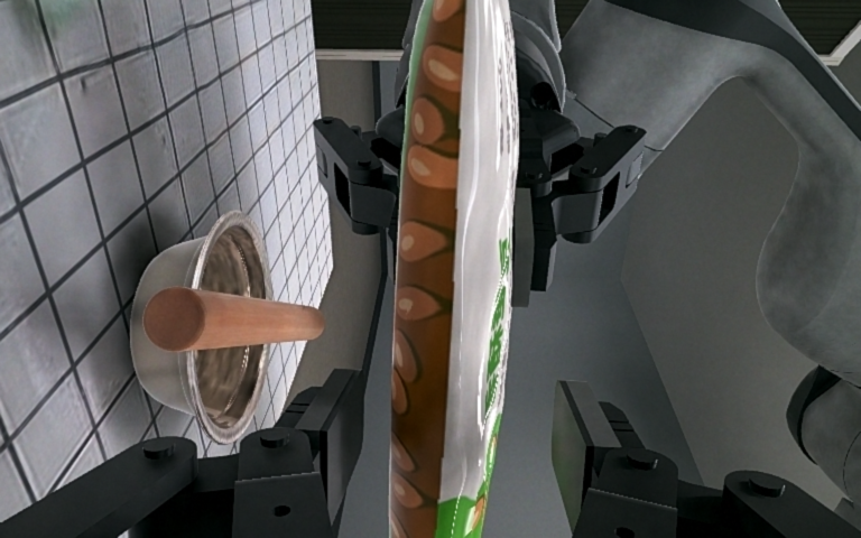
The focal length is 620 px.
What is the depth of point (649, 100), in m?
0.36
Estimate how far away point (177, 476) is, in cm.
10.1
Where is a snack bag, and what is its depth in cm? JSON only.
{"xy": [428, 406], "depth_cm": 13.0}
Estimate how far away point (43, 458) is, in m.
0.26
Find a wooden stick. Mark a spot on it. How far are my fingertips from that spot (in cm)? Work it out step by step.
Where the fingertips would meet: at (457, 418), depth ≈ 15.0 cm
Wooden stick: at (185, 306), depth ≈ 24.9 cm
Forward = object depth - fingertip depth = 24.9 - 15.0 = 9.9 cm
Right of the fingertips ≈ -10.5 cm
Down from the fingertips ≈ -2.1 cm
Distance = sqrt(forward^2 + right^2 + down^2) = sqrt(9.9^2 + (-10.5)^2 + (-2.1)^2) = 14.6 cm
